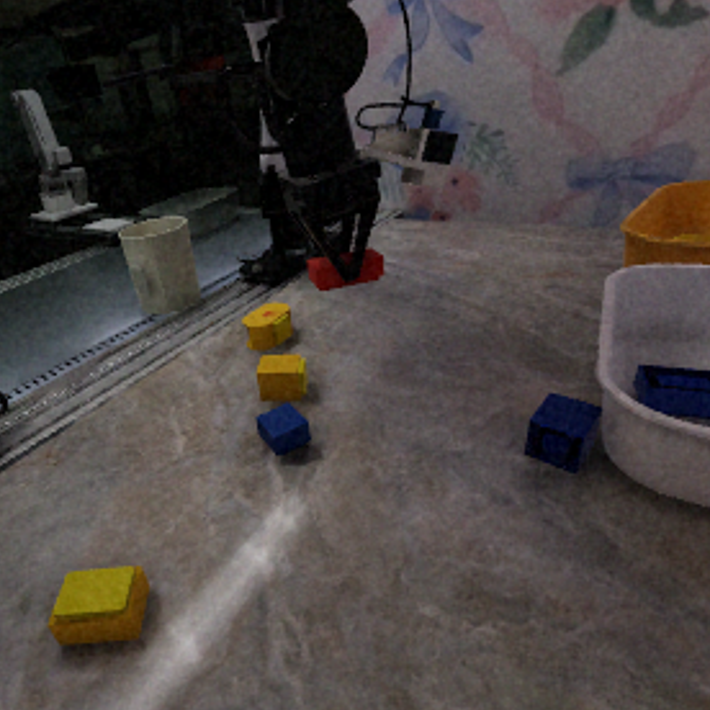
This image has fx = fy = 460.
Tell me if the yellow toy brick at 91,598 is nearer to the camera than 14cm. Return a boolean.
False
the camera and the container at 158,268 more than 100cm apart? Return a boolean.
False
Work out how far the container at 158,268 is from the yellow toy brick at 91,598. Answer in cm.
44cm
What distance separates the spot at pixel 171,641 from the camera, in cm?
25cm
